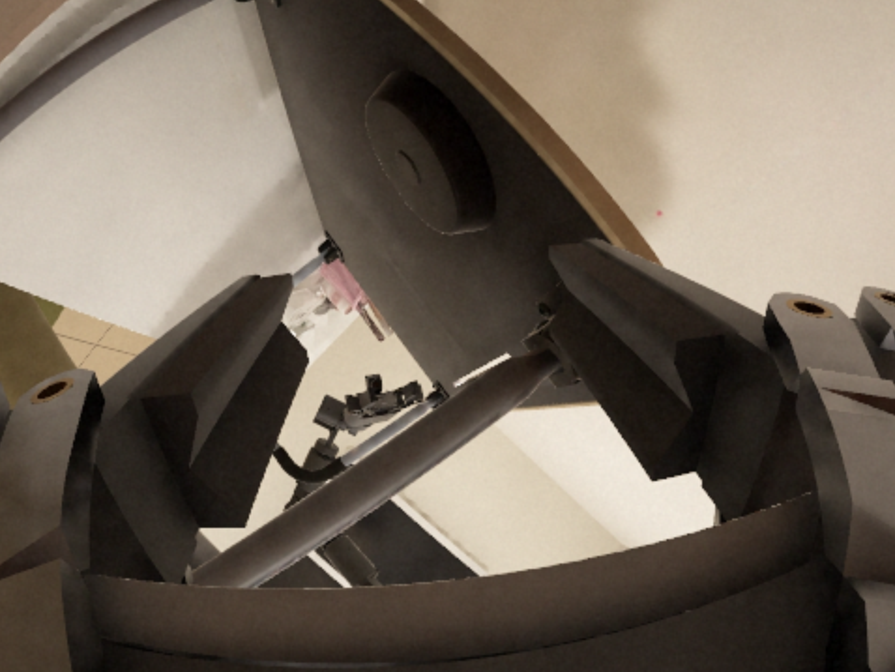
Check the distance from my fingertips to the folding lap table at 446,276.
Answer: 19.2 centimetres.
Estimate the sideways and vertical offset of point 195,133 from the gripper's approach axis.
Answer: 17.5 centimetres left, 6.5 centimetres up.
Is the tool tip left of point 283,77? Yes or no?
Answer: No.
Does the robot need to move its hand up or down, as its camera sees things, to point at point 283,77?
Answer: Up.
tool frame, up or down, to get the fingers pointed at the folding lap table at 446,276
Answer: Down.
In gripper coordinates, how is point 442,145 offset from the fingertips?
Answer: 1.0 centimetres right, 3.6 centimetres up, 7.0 centimetres forward.
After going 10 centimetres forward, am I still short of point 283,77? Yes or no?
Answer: Yes.
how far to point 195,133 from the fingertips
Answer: 32.4 centimetres.
